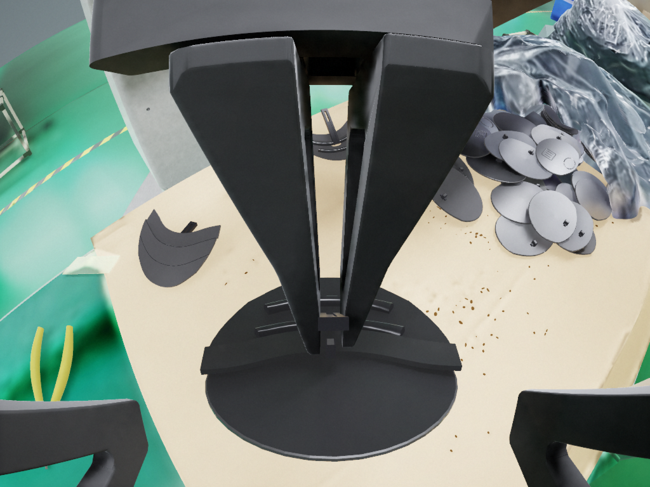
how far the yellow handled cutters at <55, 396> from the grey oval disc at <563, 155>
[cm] ~55.8 centimeters
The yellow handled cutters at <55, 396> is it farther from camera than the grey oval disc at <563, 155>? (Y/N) N
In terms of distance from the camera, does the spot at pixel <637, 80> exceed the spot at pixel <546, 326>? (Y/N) Y
